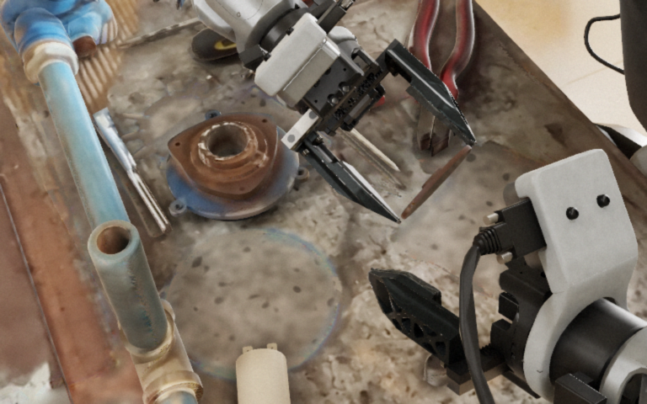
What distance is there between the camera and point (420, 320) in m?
0.46

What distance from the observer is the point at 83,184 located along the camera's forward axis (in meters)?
0.69

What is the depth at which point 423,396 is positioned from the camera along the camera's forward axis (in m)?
0.61

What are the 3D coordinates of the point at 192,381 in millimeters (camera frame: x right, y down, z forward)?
(-80, 110, 579)

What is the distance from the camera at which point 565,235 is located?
41.0cm

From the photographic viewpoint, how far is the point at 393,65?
588 millimetres

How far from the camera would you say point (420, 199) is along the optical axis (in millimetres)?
557

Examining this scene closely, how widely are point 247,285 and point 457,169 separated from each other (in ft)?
0.61

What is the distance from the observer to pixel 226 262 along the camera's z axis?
0.69 metres

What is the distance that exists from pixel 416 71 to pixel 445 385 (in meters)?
0.20

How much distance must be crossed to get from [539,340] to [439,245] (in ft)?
0.85

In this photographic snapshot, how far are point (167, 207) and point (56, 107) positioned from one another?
122 mm

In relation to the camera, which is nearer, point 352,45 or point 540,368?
point 540,368

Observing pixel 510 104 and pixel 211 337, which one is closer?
pixel 211 337

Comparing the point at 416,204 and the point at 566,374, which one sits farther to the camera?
the point at 416,204

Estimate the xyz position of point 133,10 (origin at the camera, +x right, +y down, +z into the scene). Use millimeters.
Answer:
(-174, -175, 863)

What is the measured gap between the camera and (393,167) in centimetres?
71.8
